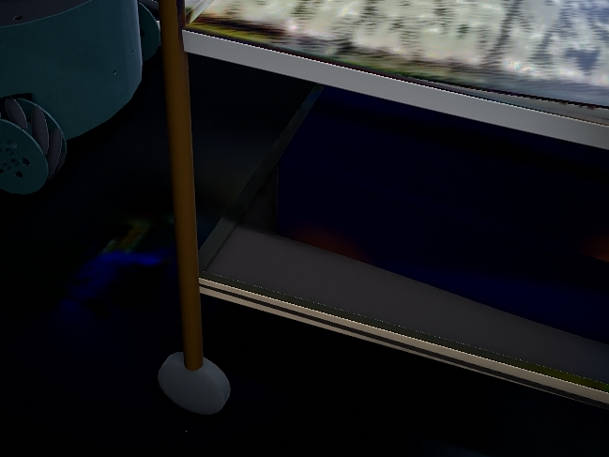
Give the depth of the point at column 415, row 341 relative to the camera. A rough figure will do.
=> 92 centimeters.
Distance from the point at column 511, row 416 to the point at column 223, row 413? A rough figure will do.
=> 35 centimeters.
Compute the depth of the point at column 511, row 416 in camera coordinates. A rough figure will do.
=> 113 centimeters.
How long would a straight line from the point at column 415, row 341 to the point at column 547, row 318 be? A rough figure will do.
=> 14 centimeters.
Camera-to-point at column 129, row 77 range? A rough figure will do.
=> 150 centimeters.
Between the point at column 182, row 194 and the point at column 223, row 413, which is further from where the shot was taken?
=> The point at column 223, row 413.
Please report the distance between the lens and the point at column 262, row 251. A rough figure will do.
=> 102 centimeters.
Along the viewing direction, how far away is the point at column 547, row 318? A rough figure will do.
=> 95 centimeters.
